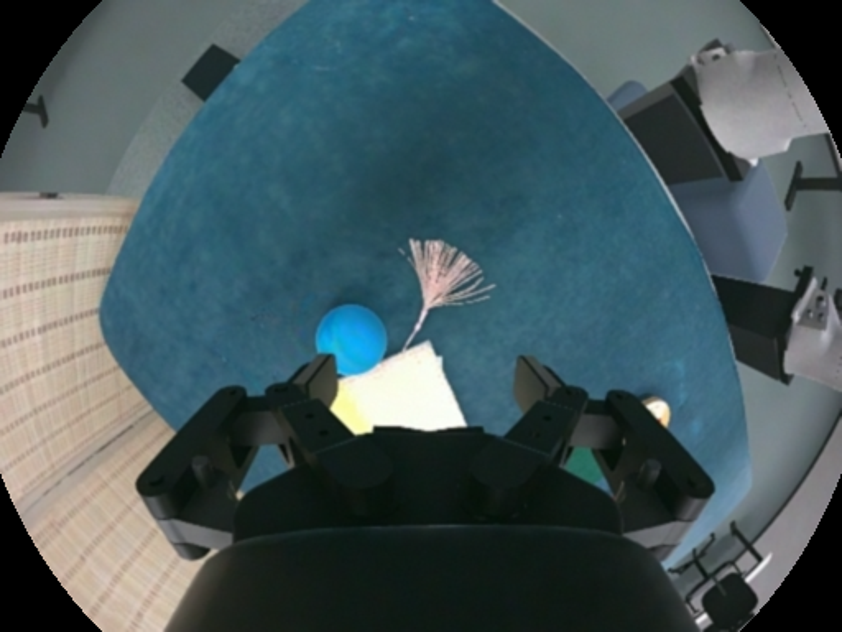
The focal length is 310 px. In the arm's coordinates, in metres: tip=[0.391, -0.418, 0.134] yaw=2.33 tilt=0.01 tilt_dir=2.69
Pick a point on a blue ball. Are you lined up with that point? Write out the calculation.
Blue ball: pixel (356, 333)
Where the gripper would land: (423, 307)
Gap right in the picture ≈ -0.054 m
Gap up in the picture ≈ -0.011 m
Picture right, in the arm's axes = (cos(yaw), sin(yaw)) = (cos(2.33), sin(2.33)) = (-0.688, 0.725)
Picture up, in the arm's axes = (-sin(yaw), cos(yaw)) = (-0.725, -0.688)
Move = gap right * picture right + gap up * picture up = -0.054 * (-0.688, 0.725) + (-0.011) * (-0.725, -0.688) = (0.045, -0.032) m
Target = tip + move = (0.391, -0.418) + (0.045, -0.032) = (0.436, -0.450) m
Length of the move = sqrt(0.045^2 + (-0.032)^2) = 0.055 m
Lined up (within 0.02 m)? 0.055 >= 0.02, so no
